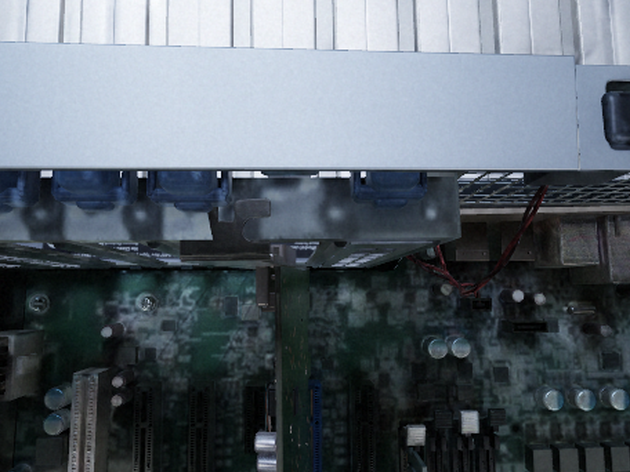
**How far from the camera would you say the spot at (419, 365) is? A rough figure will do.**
22 cm

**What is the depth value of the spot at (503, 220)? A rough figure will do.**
21 cm

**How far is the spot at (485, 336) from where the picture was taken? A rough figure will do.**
22 cm

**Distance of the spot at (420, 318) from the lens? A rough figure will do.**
22 cm

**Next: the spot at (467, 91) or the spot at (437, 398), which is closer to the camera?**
The spot at (467, 91)

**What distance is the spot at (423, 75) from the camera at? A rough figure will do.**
8 cm

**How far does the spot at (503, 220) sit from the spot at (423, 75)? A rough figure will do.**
15 cm

